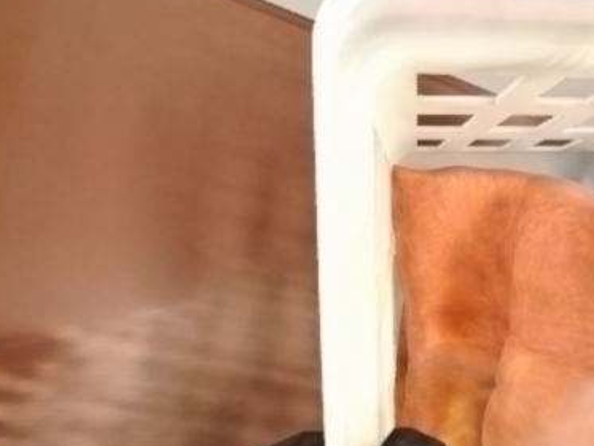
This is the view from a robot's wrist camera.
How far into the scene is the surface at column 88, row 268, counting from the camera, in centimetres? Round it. 12
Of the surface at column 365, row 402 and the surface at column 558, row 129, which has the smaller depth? surface at column 365, row 402
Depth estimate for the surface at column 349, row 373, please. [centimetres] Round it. 6
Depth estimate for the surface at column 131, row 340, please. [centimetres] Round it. 13
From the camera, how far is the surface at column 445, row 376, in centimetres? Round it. 10
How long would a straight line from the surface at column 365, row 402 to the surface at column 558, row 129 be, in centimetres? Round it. 7
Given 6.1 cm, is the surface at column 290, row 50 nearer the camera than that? no
